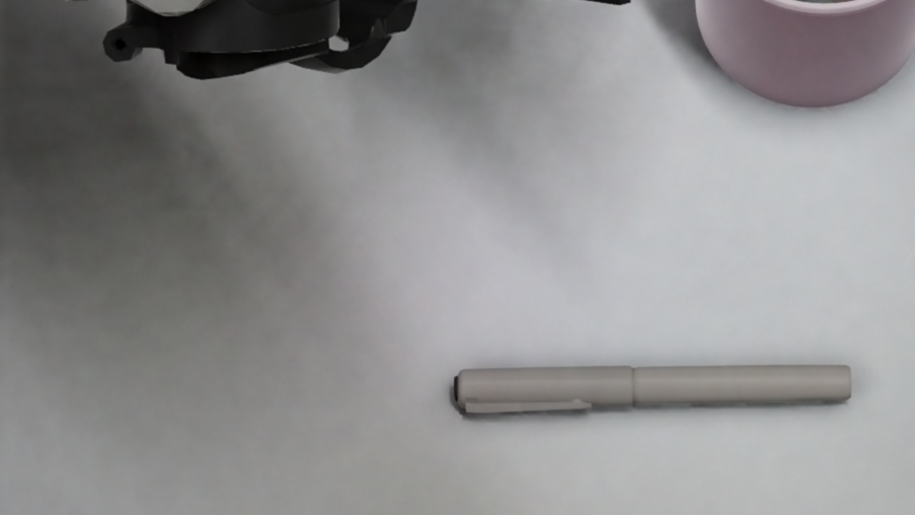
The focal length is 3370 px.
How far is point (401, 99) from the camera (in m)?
1.24
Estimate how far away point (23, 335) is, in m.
1.21
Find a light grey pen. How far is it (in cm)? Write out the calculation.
Location: (813, 379)
Edge pixels: (632, 385), (851, 382)
Apparent span = sqrt((851 - 632)^2 + (385 - 382)^2) = 219 px
Real span ≈ 7.6 cm
Depth = focal length * real span / apparent span = 3370 * 7.6 / 219 = 116.9 cm
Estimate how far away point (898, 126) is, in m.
1.23
